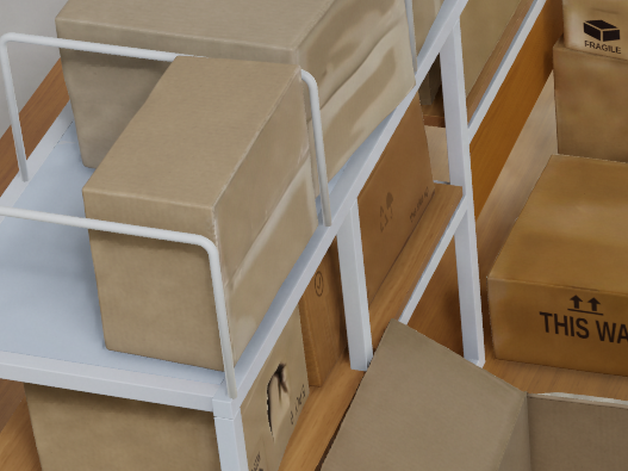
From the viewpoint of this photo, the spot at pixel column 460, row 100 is 4.3 m away.
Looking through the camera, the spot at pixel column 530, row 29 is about 4.6 m away.
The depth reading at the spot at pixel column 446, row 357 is 4.1 m.
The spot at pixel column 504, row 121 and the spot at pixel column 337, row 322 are 0.6 m apart.
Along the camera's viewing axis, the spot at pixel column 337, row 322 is 4.1 m out.
